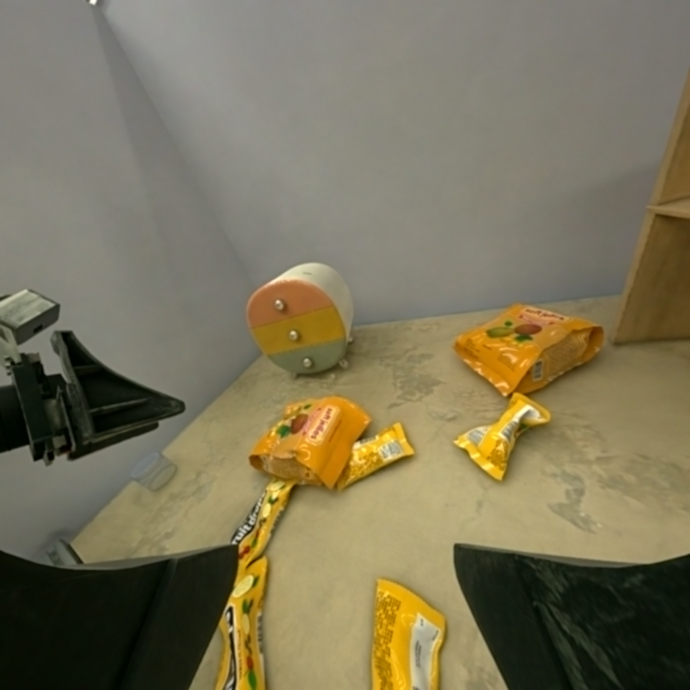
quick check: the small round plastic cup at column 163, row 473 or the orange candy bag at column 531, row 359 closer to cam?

The orange candy bag is in front.

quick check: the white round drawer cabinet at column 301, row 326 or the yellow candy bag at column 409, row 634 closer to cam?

The yellow candy bag is in front.

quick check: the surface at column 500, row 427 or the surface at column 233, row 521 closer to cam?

The surface at column 500, row 427 is in front.

